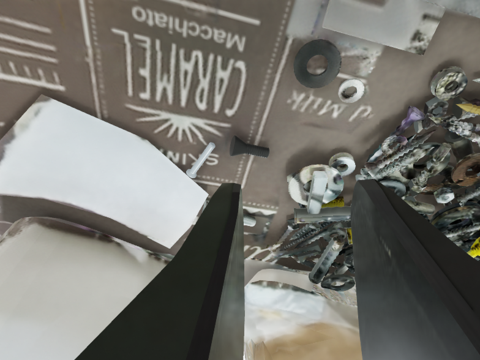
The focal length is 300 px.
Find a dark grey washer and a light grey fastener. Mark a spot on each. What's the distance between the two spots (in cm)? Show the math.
Dark grey washer: pixel (327, 75), depth ≈ 10.2 cm
Light grey fastener: pixel (206, 153), depth ≈ 12.7 cm
Gap in the image plane ≈ 5.2 cm
Depth gap = 12.7 - 10.2 = 2.5 cm
Total distance = √(gap in the image plane² + depth gap²) = √(5.2² + 2.5²) = 5.8 cm
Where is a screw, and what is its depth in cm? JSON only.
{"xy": [418, 155], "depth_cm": 11.7}
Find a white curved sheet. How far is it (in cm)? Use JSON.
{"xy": [101, 171], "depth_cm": 13.5}
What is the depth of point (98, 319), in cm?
14.3
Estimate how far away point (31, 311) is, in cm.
12.8
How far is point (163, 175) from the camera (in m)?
0.14
